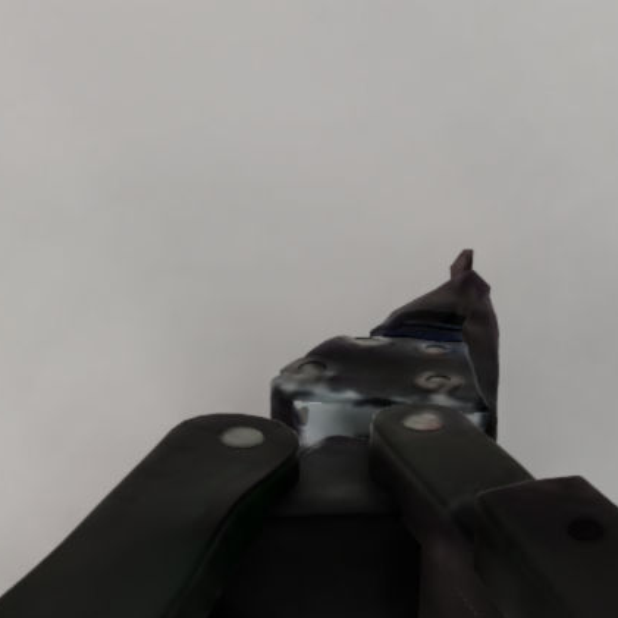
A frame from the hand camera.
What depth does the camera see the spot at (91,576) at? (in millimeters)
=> It's 83 mm away.
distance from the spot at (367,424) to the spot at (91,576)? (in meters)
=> I get 0.046 m.
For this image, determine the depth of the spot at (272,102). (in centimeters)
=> It's 29.9 cm away.
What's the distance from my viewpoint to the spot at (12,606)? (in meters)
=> It's about 0.080 m away.
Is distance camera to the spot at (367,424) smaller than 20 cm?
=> yes
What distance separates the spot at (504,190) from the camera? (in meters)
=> About 0.307 m.
